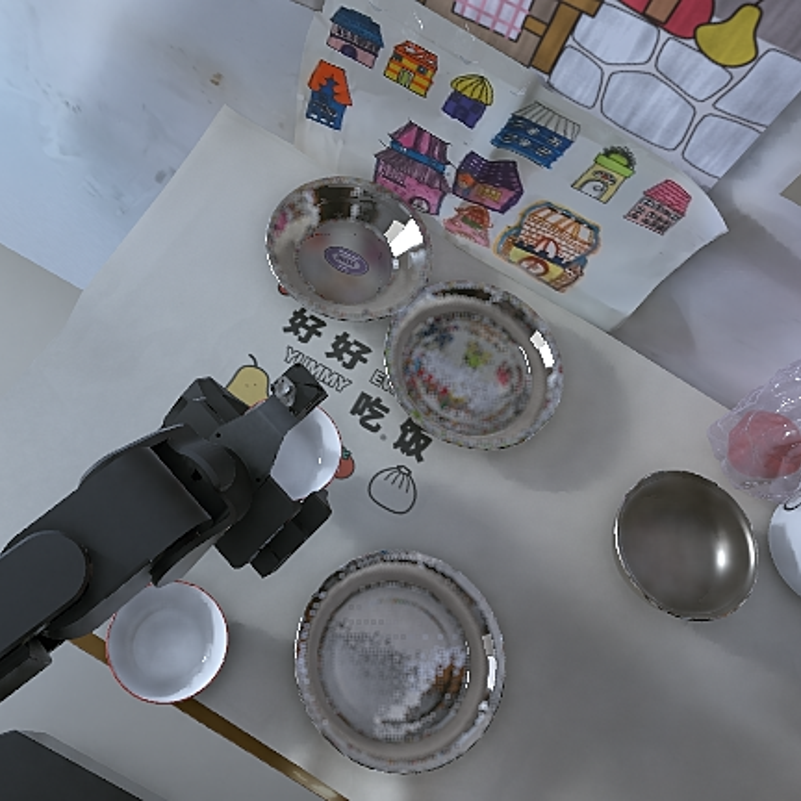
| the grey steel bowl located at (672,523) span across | 12.5 cm |
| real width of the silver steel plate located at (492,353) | 15.6 cm |
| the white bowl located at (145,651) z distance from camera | 63.1 cm |
